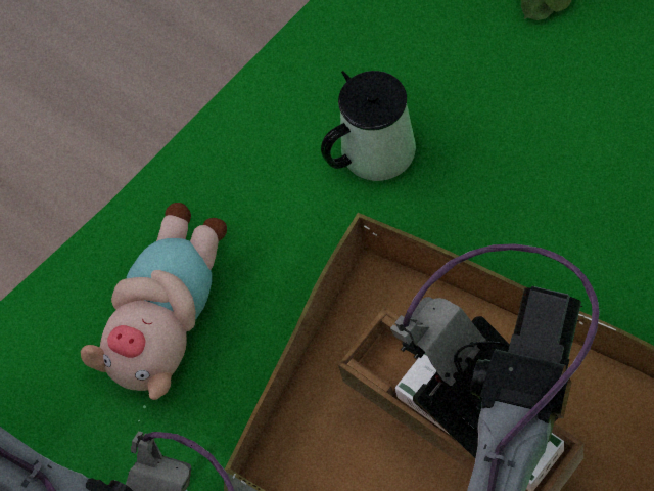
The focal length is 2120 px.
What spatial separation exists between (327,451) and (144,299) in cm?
26.4

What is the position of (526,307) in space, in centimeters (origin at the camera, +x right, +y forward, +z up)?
(18.8, 199.5, -5.8)

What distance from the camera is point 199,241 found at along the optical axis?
240.2 centimetres

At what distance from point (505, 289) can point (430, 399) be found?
0.984 feet

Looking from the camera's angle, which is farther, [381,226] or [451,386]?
[381,226]

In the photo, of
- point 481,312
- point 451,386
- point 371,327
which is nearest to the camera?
point 451,386

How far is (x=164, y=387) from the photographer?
2343mm

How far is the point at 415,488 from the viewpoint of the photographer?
2312mm

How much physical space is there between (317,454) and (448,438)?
0.656ft

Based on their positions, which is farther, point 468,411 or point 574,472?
point 574,472

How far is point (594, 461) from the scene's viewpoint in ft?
7.57

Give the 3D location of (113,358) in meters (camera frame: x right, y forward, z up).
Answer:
(-0.235, 2.342, -0.125)

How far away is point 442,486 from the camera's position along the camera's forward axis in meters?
2.31

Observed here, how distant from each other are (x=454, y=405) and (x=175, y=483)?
30.2 centimetres

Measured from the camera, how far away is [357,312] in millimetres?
2417

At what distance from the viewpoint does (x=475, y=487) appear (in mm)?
1871

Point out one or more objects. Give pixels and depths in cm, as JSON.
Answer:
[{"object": "white container", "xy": [391, 141], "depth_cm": 244.0}, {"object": "pink plush pig", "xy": [174, 285], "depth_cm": 235.8}]

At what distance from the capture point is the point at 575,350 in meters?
2.37
